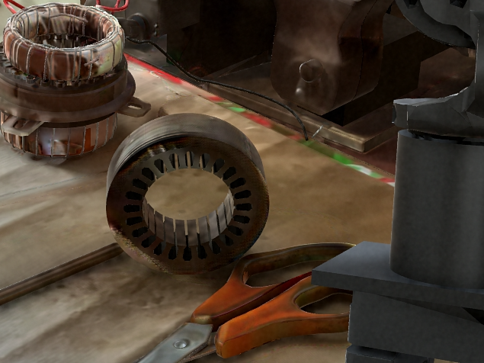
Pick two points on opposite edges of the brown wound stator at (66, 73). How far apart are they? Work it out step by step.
Physical size ≈ 11.3 cm
Opposite edges: (53, 2), (82, 153)
Apparent size = √((82 − 53)² + (153 − 2)²) = 154 px
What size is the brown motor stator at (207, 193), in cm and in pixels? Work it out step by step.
Physical size ≈ 9.6 cm
Opposite edges: (106, 193), (269, 193)
Apparent size = 269 − 106 = 163 px
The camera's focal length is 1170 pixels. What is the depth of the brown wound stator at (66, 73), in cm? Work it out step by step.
Depth = focal length × physical size / apparent size = 1170 × 11.3 / 154 = 85.9 cm
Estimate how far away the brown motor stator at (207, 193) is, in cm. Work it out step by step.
Depth = focal length × physical size / apparent size = 1170 × 9.6 / 163 = 68.9 cm
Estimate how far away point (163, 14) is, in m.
1.079
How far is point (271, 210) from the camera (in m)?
0.794
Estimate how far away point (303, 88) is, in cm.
104.7
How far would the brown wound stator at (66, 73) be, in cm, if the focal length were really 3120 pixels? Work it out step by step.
Depth = focal length × physical size / apparent size = 3120 × 11.3 / 154 = 228.9 cm
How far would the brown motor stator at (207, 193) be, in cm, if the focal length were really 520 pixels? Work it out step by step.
Depth = focal length × physical size / apparent size = 520 × 9.6 / 163 = 30.6 cm
